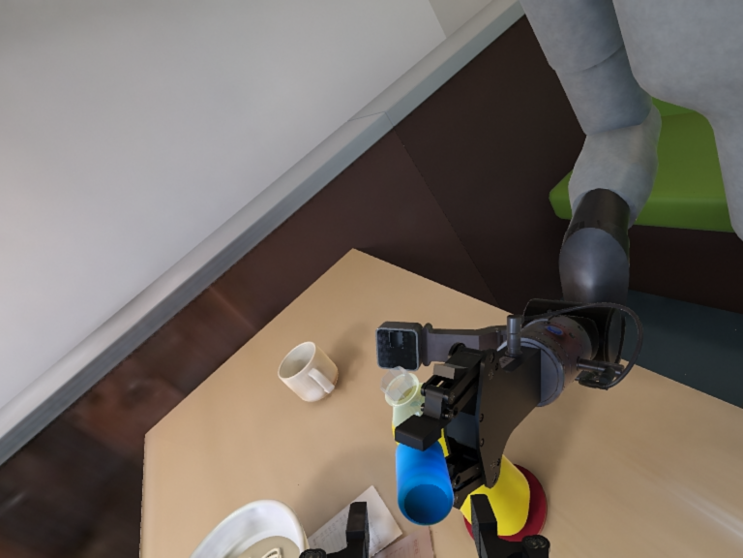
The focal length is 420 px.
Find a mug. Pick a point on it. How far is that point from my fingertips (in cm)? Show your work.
Where the fingertips would meet: pixel (419, 520), depth: about 18.3 cm
Mug: pixel (305, 374), depth: about 71.8 cm
Ahead = object depth - fingertip depth = 71.8 - 18.3 = 53.5 cm
Right of the fingertips: about -15.4 cm
Down from the fingertips: about 5.8 cm
Distance = sqrt(ahead^2 + right^2 + down^2) = sqrt(53.5^2 + (-15.4)^2 + 5.8^2) = 56.0 cm
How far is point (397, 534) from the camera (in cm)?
48.7
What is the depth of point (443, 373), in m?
0.233
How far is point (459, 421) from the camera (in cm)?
25.3
